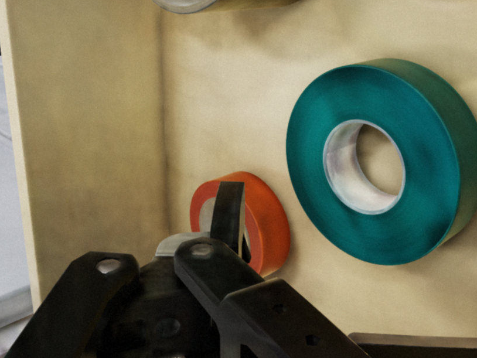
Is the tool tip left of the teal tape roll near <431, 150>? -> yes
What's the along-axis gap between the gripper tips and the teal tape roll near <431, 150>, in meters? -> 0.013 m
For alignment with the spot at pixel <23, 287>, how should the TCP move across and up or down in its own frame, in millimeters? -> left by 176 mm / down by 118 mm
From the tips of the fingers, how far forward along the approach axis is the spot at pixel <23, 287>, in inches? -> 5.0 in
